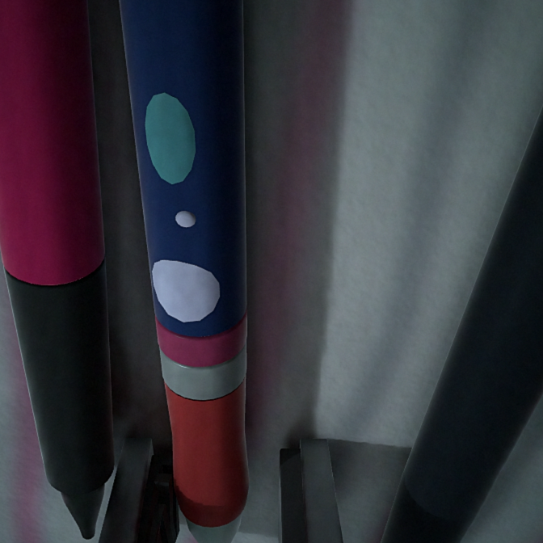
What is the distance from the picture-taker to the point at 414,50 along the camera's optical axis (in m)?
0.073

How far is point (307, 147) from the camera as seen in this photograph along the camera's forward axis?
0.259ft

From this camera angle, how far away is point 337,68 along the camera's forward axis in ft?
0.242

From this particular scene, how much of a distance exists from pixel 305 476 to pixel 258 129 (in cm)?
5.0

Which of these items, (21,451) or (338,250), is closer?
(338,250)

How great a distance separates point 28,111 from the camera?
6.4 centimetres

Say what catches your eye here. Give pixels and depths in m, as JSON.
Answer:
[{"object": "navy pen", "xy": [186, 69], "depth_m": 0.062}]

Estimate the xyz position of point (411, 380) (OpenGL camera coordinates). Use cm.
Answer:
(1.9, -1.5, -10.1)

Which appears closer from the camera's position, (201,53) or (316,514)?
(201,53)

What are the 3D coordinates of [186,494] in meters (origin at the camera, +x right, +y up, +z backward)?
(-0.012, -0.030, -0.100)

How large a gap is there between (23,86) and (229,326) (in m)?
0.033

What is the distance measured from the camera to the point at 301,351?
9.7 centimetres

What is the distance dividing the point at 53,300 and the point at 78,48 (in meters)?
0.027

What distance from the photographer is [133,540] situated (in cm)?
9.4

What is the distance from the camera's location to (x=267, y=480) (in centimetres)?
11.4

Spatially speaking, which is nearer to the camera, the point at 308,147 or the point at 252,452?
the point at 308,147

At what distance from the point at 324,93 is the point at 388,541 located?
7.0 cm

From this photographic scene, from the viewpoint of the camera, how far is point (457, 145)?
0.259ft
